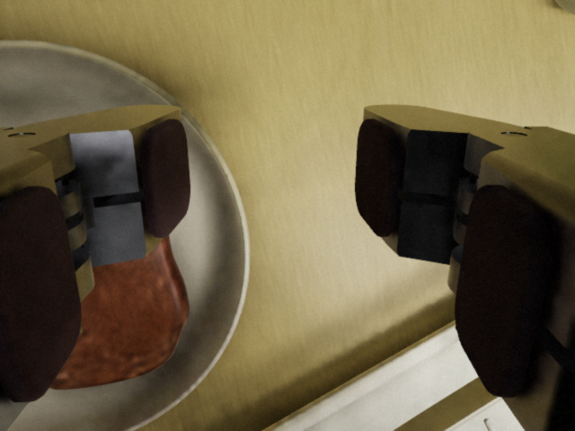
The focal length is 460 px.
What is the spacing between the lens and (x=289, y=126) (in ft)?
0.893

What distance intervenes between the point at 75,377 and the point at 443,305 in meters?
0.231

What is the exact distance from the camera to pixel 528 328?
60mm

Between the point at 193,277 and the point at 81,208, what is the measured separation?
0.584 feet

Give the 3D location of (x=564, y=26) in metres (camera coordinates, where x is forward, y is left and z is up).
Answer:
(0.283, -0.172, 0.118)

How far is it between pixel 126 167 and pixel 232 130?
0.543ft

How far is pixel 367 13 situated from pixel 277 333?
0.203 m

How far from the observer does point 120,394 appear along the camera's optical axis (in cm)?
27.4

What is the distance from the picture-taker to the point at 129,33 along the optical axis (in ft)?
0.831

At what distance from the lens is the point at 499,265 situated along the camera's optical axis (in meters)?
0.065

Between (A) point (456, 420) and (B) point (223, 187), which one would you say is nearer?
(A) point (456, 420)

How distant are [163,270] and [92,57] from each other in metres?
0.114

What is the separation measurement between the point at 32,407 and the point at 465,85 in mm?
324

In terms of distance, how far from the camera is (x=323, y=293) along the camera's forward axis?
29.2 centimetres

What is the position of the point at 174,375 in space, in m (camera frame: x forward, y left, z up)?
(0.270, 0.067, -0.095)

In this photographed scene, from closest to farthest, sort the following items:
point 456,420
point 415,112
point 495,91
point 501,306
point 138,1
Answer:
point 501,306 < point 415,112 < point 456,420 < point 138,1 < point 495,91

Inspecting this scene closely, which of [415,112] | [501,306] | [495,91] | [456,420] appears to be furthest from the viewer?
[495,91]

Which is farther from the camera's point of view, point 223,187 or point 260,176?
point 260,176

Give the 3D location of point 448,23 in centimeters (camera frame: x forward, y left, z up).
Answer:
(27.4, -9.7, 11.6)

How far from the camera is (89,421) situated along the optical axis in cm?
26.3

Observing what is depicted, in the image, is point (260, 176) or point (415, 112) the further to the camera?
point (260, 176)

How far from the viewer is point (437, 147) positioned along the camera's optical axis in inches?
4.15

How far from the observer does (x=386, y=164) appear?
11.5cm
